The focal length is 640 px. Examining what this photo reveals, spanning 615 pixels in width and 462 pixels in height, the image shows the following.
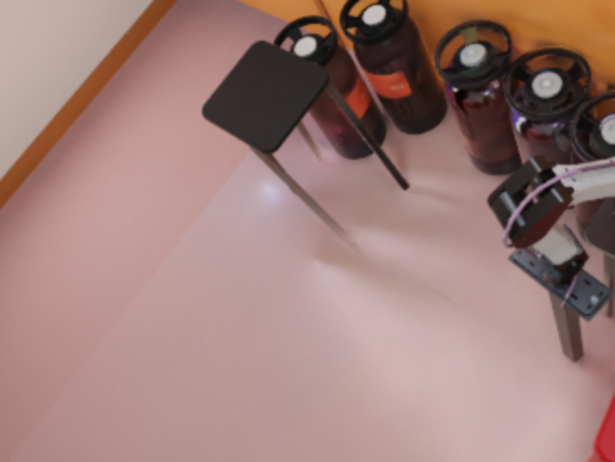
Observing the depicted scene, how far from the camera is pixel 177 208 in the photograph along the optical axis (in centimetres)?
281.7

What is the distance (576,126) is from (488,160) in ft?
1.884

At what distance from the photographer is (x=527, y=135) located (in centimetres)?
178.3

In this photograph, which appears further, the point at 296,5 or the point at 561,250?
the point at 296,5

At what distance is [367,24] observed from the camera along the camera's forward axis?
2.062 meters

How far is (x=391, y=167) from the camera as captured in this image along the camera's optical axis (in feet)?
7.490

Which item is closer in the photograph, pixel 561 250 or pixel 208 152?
pixel 561 250

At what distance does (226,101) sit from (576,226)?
3.946 feet

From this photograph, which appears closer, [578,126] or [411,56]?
[578,126]

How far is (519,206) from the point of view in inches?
37.97

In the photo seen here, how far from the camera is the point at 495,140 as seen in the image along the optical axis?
2.044 meters

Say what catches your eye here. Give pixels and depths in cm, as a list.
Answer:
- keg (483,65): 182.9 cm

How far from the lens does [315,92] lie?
1814mm

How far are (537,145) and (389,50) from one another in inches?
23.14

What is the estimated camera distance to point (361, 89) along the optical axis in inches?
88.92

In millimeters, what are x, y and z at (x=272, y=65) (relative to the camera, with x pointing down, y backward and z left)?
(-499, -1921, 105)

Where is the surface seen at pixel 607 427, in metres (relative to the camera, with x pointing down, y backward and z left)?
(0.454, -1.467, -0.694)

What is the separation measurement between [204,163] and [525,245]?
2034 mm
